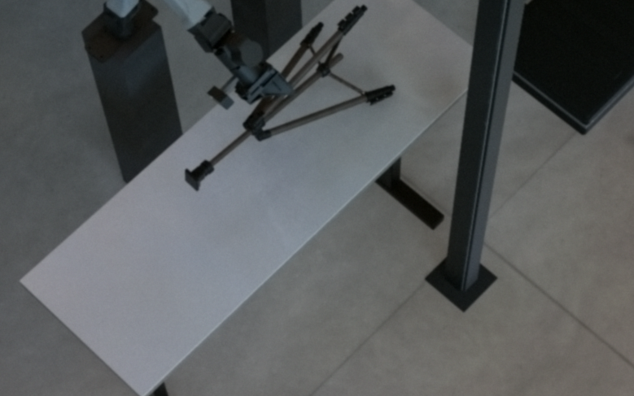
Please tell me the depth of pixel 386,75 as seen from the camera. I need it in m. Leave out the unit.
3.95
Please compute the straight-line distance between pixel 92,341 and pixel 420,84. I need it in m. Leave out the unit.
1.02
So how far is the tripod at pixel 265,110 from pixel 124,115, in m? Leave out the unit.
0.62
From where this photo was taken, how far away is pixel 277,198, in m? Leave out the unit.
3.81
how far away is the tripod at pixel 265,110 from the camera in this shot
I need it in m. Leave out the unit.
3.71
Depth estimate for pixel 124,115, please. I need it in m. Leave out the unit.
4.20
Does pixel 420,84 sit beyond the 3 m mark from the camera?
yep
